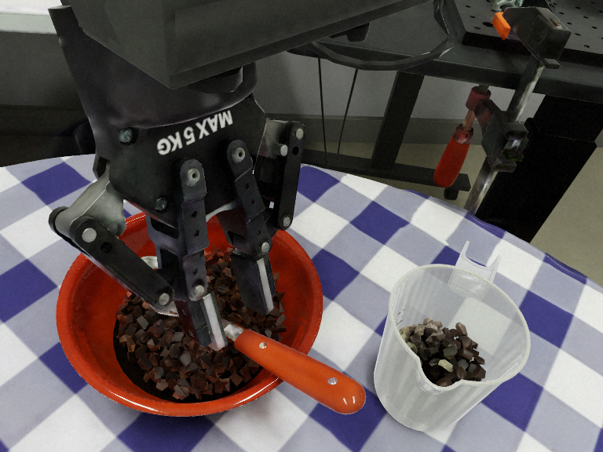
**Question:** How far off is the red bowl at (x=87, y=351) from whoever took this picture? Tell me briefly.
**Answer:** The camera is 11.4 in from the red bowl at (x=87, y=351).

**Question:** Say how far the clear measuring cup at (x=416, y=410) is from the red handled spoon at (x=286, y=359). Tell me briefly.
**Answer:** It comes to 3.6 in.

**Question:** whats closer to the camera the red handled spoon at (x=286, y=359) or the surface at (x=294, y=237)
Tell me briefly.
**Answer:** The red handled spoon at (x=286, y=359), by the look of it.

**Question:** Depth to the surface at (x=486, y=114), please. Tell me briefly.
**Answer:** It's about 18.2 in away.

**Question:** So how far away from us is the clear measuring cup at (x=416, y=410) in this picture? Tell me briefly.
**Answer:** Somewhere near 11.9 in.

